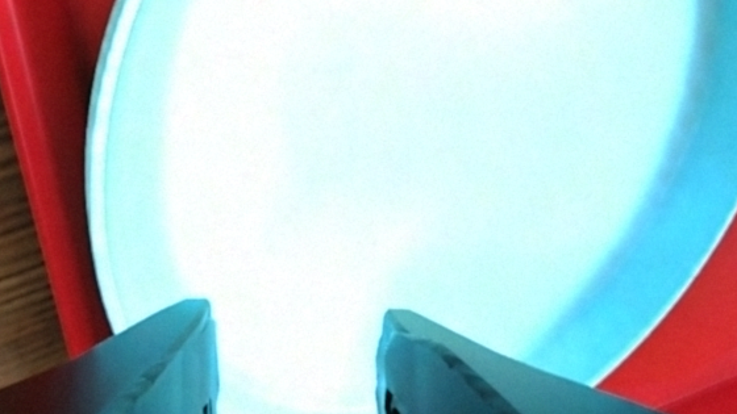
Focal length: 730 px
the point at (728, 337) lateral side vs the fingertips - right
the point at (728, 337) along-axis offset from the jaw tips - 15.6 centimeters
